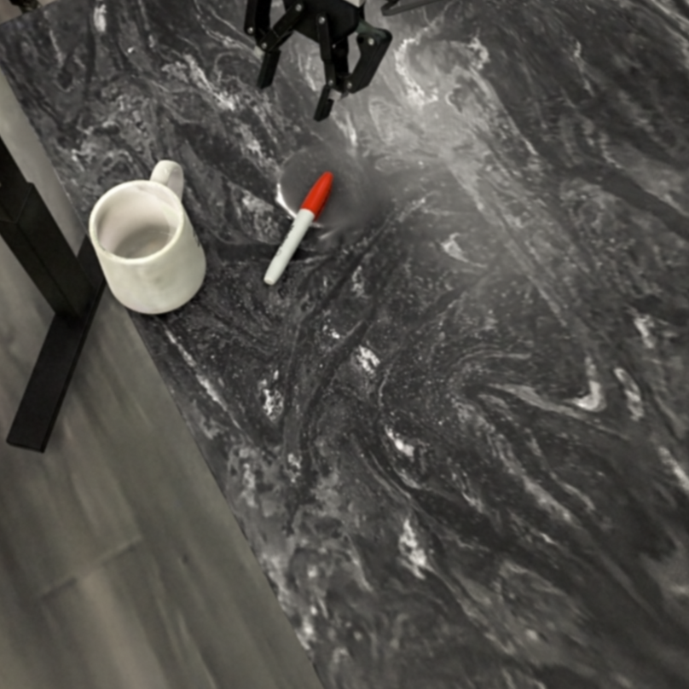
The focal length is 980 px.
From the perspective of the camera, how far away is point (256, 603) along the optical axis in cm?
182.4

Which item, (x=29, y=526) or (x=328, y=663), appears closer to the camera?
(x=328, y=663)

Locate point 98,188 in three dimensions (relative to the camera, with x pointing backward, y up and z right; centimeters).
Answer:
(-104.3, 16.7, -26.3)

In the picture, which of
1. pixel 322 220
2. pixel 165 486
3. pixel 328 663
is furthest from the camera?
pixel 165 486

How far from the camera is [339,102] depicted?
1080 millimetres

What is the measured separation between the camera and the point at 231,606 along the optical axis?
1.823 meters

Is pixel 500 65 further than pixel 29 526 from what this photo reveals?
No

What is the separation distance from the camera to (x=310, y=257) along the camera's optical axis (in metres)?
1.005

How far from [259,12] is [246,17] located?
0.77 inches

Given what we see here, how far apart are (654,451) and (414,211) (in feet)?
1.104

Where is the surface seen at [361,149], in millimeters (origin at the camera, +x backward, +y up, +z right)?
(-1055, 210, 18)

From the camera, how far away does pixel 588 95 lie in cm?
107.7

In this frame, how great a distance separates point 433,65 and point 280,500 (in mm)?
519

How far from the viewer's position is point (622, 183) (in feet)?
3.387

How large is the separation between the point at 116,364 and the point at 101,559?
0.394m

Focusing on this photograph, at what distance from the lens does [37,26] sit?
1.131 m

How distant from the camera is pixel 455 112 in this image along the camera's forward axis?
42.18 inches
